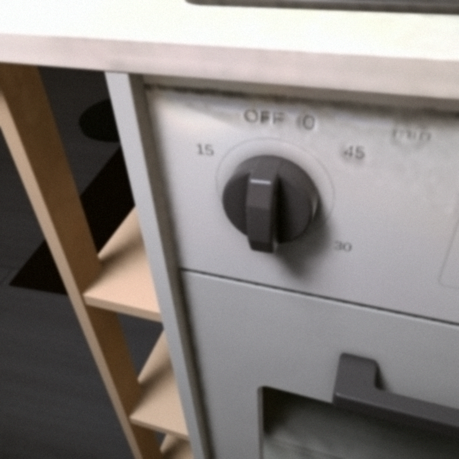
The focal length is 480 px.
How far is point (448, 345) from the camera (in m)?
0.237
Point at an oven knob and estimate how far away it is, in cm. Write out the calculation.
Position in the image: (269, 200)
Edges: (242, 162), (298, 237)
Span in pixels = √((298 - 242)² + (237 - 162)²) = 94 px
True span ≈ 4.0 cm
Depth = focal length · true span / span in pixels = 480 · 4.0 / 94 = 20.4 cm
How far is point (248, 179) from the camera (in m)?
0.187
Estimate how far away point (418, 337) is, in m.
0.240
